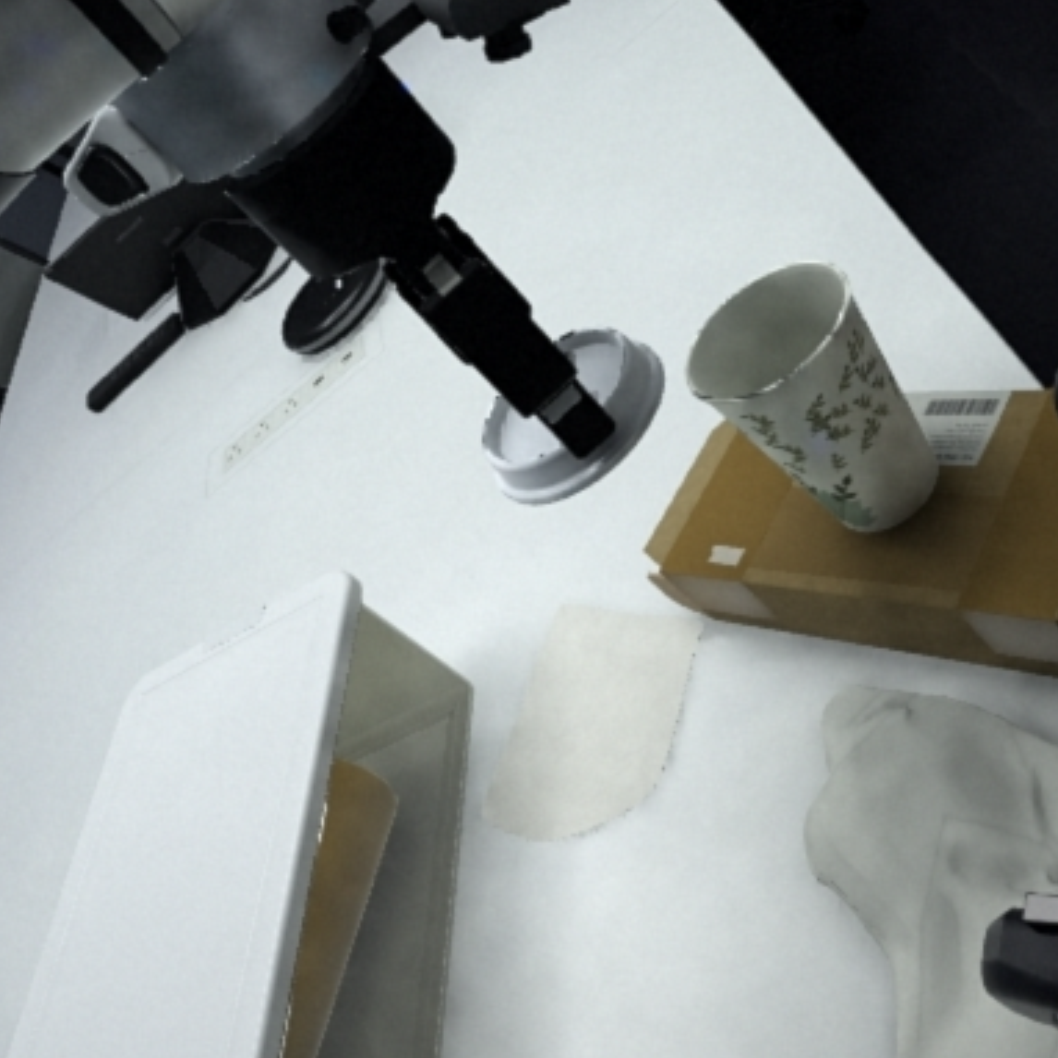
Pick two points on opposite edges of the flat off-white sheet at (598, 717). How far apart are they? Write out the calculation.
Physical size ≈ 14.0 cm
Edge pixels: (552, 841), (637, 615)
Size in pixels = sqrt((637 - 552)^2 + (841 - 615)^2) = 241 px
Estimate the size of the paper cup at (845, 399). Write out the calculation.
Physical size ≈ 13.1 cm
Edge pixels: (728, 298), (935, 477)
Size in pixels = sqrt((935 - 728)^2 + (477 - 298)^2) = 274 px
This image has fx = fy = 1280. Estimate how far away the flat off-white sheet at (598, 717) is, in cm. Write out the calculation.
Depth = focal length * physical size / size in pixels = 1280 * 14.0 / 241 = 74.4 cm
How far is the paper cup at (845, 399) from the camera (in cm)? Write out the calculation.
Depth = focal length * physical size / size in pixels = 1280 * 13.1 / 274 = 61.2 cm
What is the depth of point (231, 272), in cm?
153.2
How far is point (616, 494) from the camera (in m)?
0.860
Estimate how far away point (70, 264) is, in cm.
148.5
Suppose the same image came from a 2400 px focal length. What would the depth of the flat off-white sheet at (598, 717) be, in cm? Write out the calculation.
Depth = focal length * physical size / size in pixels = 2400 * 14.0 / 241 = 139.4 cm
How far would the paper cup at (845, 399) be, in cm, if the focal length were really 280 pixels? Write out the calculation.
Depth = focal length * physical size / size in pixels = 280 * 13.1 / 274 = 13.4 cm
